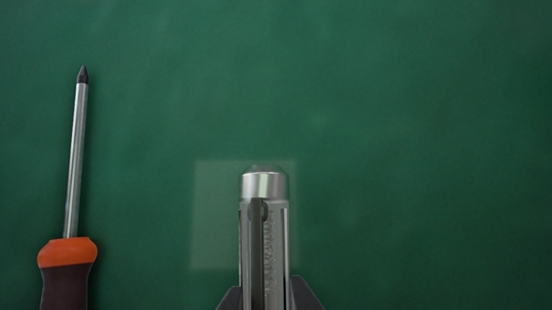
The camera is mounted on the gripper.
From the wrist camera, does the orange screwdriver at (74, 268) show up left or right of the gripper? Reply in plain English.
Pretty sure it's left.
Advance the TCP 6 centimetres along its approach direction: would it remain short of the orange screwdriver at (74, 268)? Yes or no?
No
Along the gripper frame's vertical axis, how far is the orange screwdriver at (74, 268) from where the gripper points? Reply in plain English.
Go 1.2 centimetres down.
